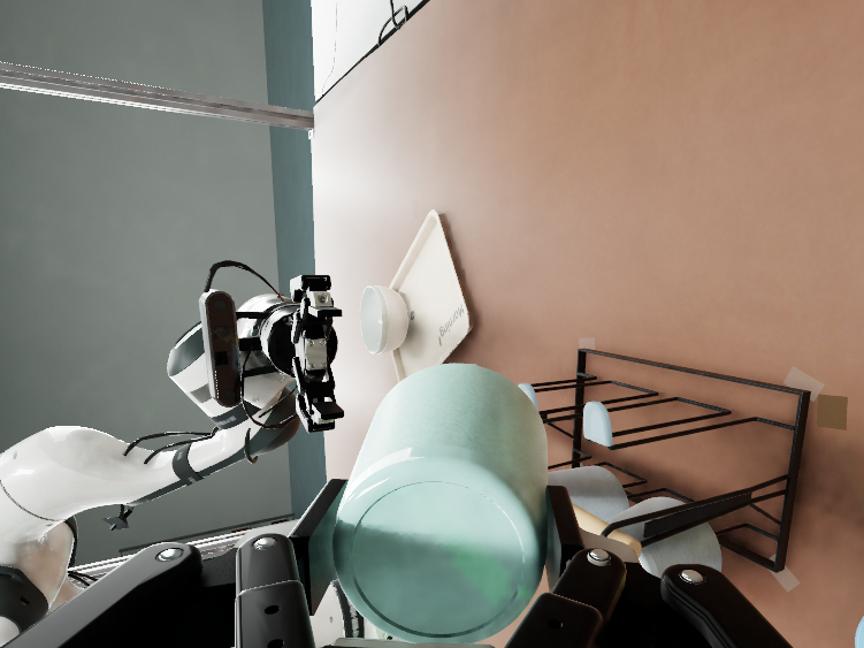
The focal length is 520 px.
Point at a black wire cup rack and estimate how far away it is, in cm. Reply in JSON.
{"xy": [725, 504], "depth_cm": 33.6}
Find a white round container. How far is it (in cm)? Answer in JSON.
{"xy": [379, 320], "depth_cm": 99.1}
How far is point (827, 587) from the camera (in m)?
0.361
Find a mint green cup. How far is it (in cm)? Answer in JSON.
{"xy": [414, 511], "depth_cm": 13.6}
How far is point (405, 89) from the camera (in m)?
0.868
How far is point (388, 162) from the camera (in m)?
0.961
